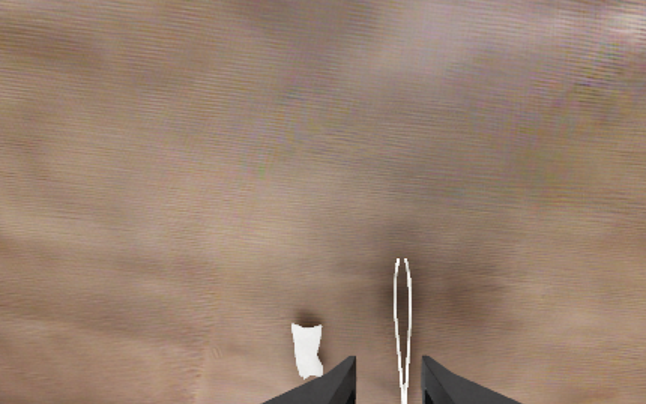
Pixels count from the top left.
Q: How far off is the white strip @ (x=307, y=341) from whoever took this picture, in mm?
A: Around 210 millimetres.
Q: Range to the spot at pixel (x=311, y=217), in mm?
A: Around 202 millimetres.
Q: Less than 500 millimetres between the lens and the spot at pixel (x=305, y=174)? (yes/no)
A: Yes.
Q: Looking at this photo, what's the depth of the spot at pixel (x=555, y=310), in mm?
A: Around 197 millimetres.
